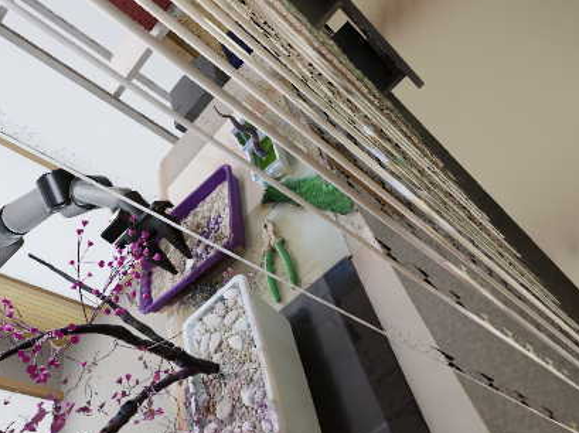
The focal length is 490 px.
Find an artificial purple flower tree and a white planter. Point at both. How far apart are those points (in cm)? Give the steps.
Artificial purple flower tree: pixel (190, 370), depth ~ 63.7 cm
White planter: pixel (268, 375), depth ~ 59.5 cm
Difference in the image plane ~ 10.1 cm
Depth difference = 63.7 - 59.5 = 4.2 cm
Total distance = sqrt(difference in the image plane**2 + depth difference**2) = sqrt(10.1**2 + 4.2**2) = 10.9 cm
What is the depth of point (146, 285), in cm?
113.5
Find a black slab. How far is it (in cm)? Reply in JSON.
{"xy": [368, 395], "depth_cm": 62.6}
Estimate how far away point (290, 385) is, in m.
0.647
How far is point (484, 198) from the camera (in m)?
1.592
